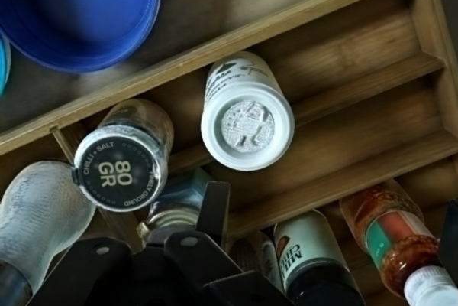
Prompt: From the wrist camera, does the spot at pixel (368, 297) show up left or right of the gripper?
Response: right

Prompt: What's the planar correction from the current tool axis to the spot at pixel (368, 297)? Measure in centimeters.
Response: right: 7.6 cm, down: 19.4 cm

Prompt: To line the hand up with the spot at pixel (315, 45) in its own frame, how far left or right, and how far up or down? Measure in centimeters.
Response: right: 1.8 cm, up: 2.6 cm

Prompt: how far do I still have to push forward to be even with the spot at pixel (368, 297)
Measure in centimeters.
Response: 22.2 cm

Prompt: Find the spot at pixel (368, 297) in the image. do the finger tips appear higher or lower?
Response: higher

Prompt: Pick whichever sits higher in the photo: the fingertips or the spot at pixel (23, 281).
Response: the fingertips

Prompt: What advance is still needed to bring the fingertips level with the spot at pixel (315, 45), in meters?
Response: 0.217 m

